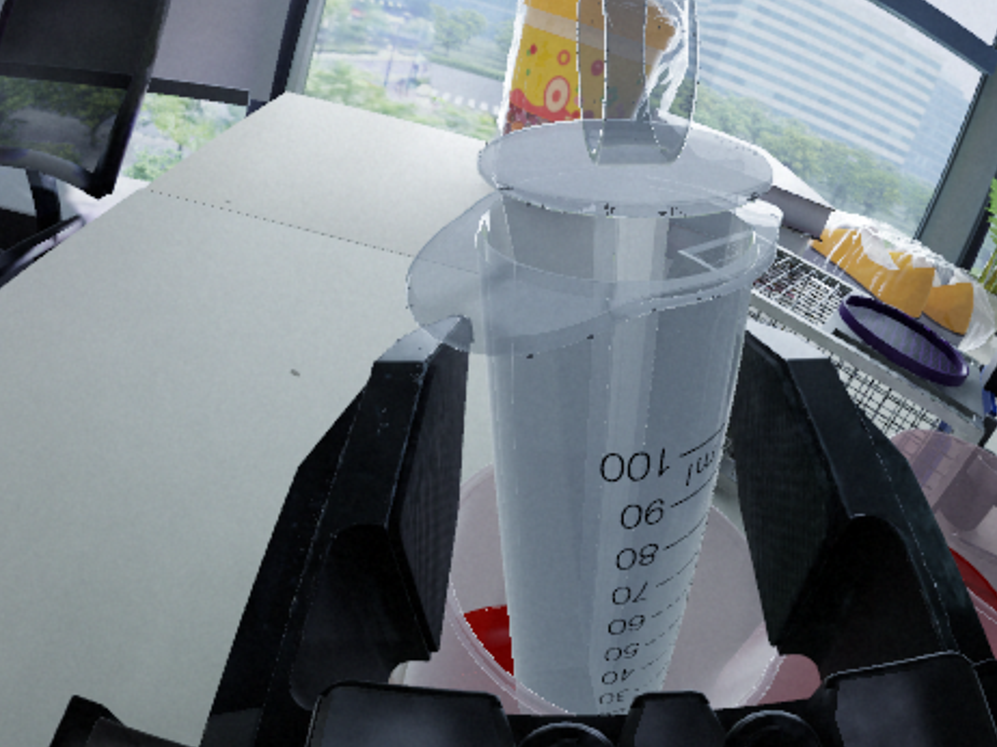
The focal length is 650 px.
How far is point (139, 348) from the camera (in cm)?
27.1
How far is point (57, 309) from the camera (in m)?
0.270
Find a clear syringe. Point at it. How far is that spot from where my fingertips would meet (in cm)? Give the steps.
Where the fingertips would meet: at (604, 320), depth ≈ 10.5 cm
Clear syringe: at (592, 538), depth ≈ 8.9 cm
Ahead = object depth - fingertip depth = 8.9 - 10.5 = -1.6 cm
Right of the fingertips ≈ -0.3 cm
Down from the fingertips ≈ 3.1 cm
Total distance = √(ahead² + right² + down²) = √((-1.6)² + (-0.3)² + 3.1²) = 3.5 cm
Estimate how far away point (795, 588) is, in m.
0.062
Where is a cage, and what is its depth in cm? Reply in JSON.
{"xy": [967, 413], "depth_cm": 24.9}
